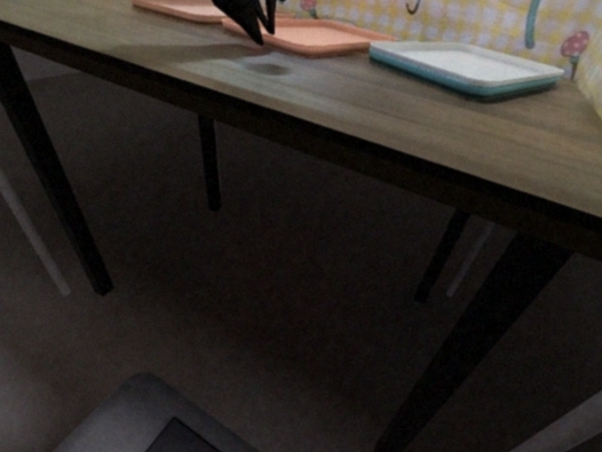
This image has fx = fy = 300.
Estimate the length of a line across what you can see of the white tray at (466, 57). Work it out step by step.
Real span ~ 24.3 cm
Edge pixels: (377, 41), (533, 80)
Span in pixels = sqrt((533 - 377)**2 + (80 - 41)**2) = 161 px
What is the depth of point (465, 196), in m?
0.235
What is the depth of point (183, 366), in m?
0.768
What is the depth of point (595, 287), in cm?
119.1
